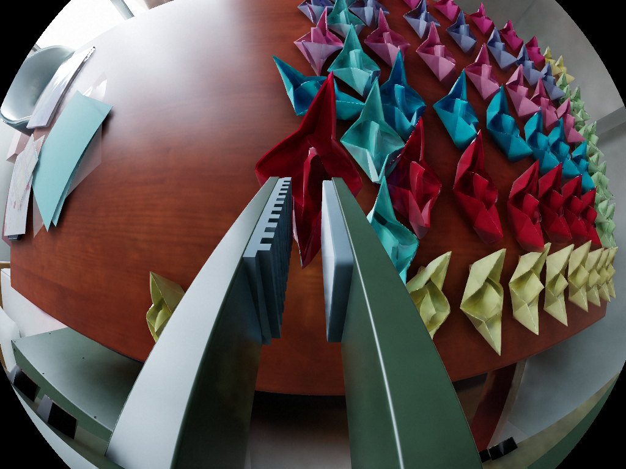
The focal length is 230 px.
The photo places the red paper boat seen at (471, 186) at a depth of 14.1cm.
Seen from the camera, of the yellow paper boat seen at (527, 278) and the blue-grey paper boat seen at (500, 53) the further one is the blue-grey paper boat.
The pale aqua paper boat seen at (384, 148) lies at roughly 14.3cm from the camera.
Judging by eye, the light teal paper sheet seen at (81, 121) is 15.4cm from the camera.
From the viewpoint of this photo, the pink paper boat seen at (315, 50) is 14.7cm away.
